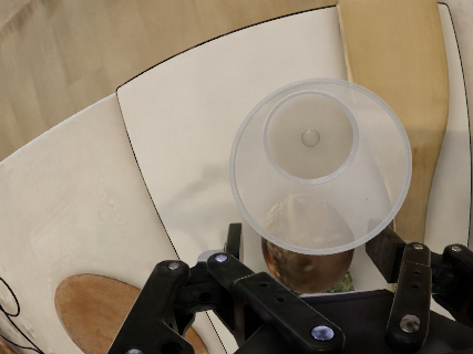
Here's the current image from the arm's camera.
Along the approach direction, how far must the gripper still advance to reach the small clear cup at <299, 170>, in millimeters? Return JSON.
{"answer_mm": 13}

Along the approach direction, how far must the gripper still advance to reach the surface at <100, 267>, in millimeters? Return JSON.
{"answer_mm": 53}

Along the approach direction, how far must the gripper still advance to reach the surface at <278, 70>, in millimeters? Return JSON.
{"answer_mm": 10}

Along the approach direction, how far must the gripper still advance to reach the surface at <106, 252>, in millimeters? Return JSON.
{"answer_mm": 49}

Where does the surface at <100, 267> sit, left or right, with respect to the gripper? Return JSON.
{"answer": "left"}

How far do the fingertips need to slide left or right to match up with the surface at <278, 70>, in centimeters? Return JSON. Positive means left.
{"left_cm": 1.7}

